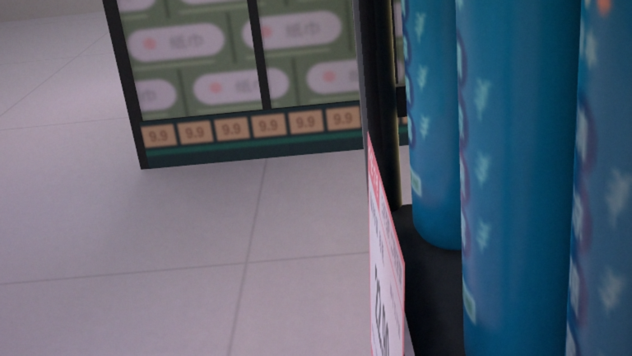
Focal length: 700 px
- From where this photo was taken, how far away is the point at (x=76, y=322)? Use a full sentence.
- The point at (x=76, y=322) lies at roughly 1.54 meters from the camera.
- The point at (x=336, y=235) and the point at (x=239, y=283): distance? Use a full sentence.
- The point at (x=336, y=235) and the point at (x=239, y=283) are 0.30 meters apart.
- closer one? the point at (x=605, y=88) / the point at (x=336, y=235)
Use a full sentence.
- From the camera's viewpoint, the closer of the point at (x=605, y=88) and the point at (x=336, y=235) is the point at (x=605, y=88).
